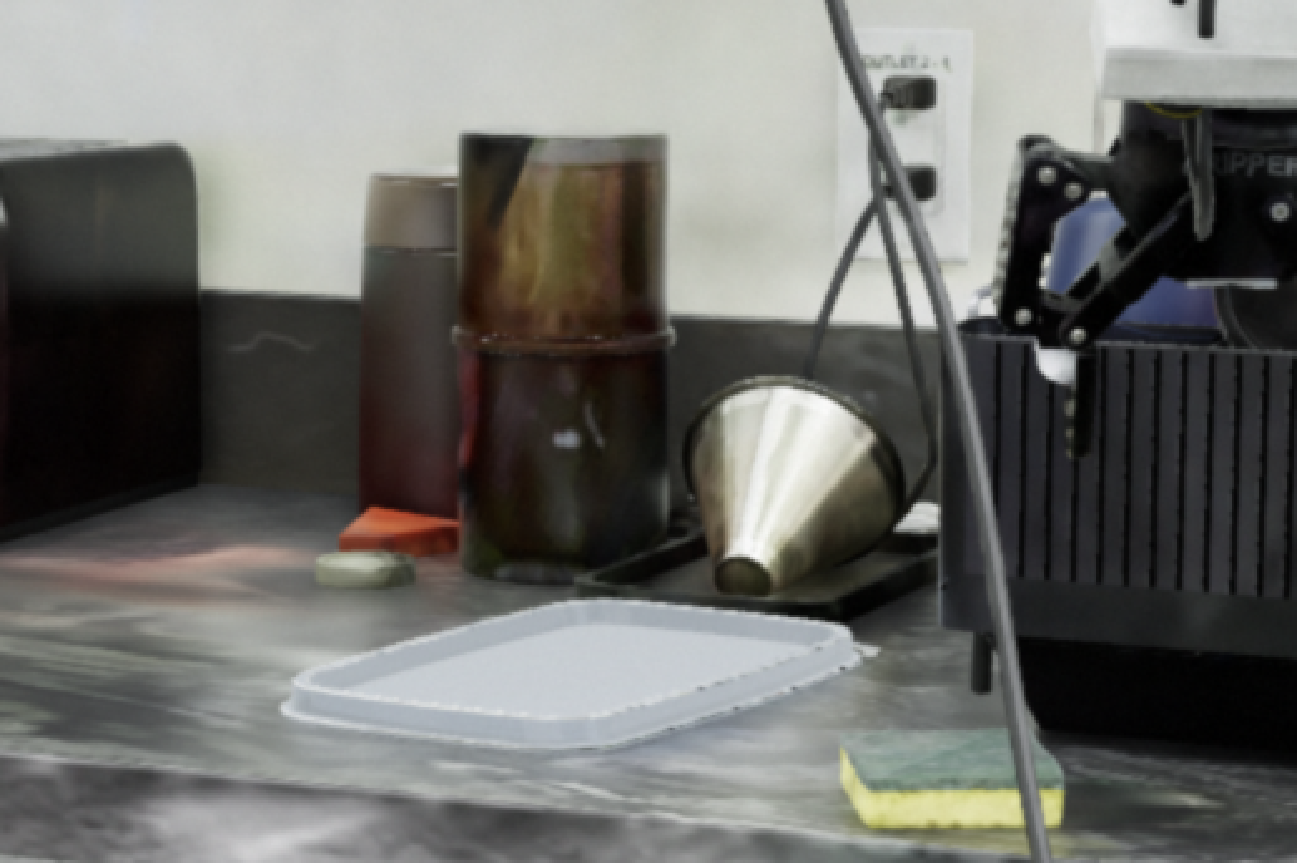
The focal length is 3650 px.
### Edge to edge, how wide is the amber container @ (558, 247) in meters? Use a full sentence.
Side to side, the width of the amber container @ (558, 247) is about 0.10 m.

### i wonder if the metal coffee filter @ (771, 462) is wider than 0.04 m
yep

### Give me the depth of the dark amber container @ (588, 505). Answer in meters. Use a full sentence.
The camera is separated from the dark amber container @ (588, 505) by 1.70 m.

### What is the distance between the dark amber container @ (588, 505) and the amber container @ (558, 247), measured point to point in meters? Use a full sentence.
The direct distance between the dark amber container @ (588, 505) and the amber container @ (558, 247) works out to 0.12 m.

